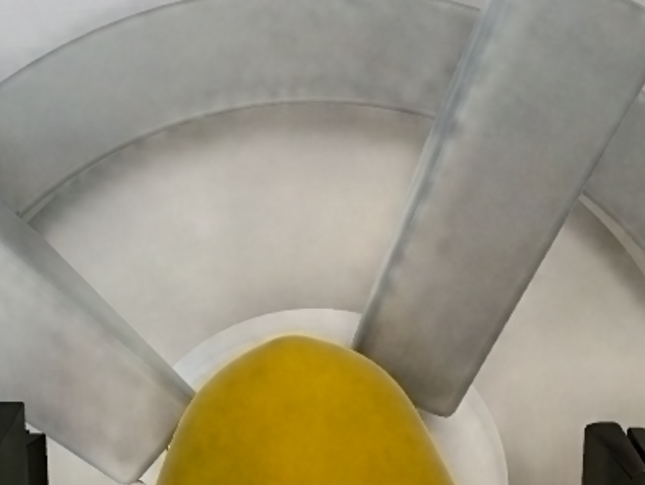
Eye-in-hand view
From the viewpoint of this photo, pixel (209, 31) is 0.116 m away.
Along the camera's viewing axis, pixel (110, 407) is 0.113 m out.
As the crow flies, pixel (110, 407) to pixel (87, 270) is 0.024 m.
The photo places pixel (87, 270) at a depth of 0.132 m.
